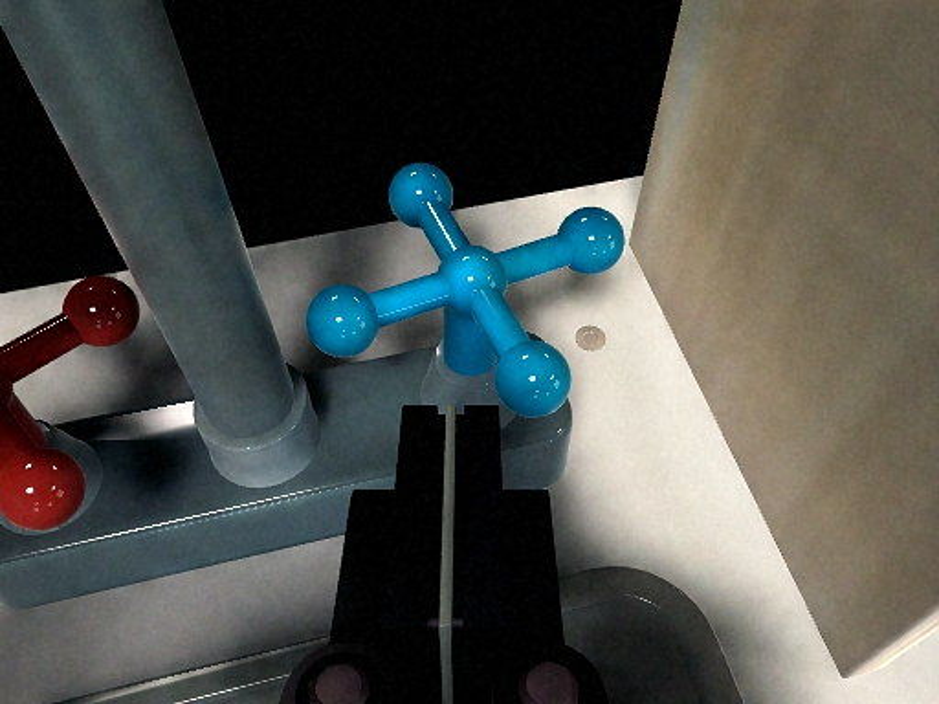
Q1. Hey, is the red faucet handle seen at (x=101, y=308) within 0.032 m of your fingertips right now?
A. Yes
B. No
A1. B

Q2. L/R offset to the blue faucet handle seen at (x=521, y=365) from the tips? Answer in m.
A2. 0.011 m to the right

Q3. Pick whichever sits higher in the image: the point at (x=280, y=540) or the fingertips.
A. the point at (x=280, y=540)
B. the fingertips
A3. B

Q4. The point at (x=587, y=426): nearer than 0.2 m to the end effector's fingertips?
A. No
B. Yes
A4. B

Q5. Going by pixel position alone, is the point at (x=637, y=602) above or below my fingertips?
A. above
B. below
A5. B

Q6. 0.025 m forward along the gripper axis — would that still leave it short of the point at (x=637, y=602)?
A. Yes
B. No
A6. B

